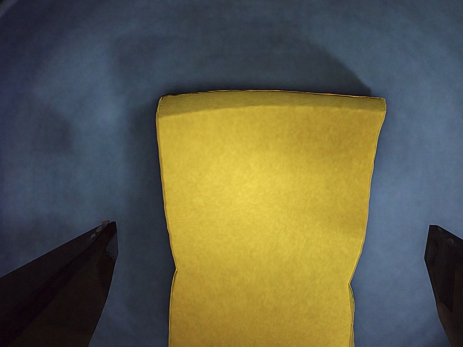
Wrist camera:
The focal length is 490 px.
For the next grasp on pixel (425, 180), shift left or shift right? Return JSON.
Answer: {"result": "right"}
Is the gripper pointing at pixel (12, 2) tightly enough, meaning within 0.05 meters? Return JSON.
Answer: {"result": false}
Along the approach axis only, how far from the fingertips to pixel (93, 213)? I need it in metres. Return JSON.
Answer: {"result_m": 0.037}
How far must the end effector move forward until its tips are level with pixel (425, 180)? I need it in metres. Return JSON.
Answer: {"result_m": 0.037}
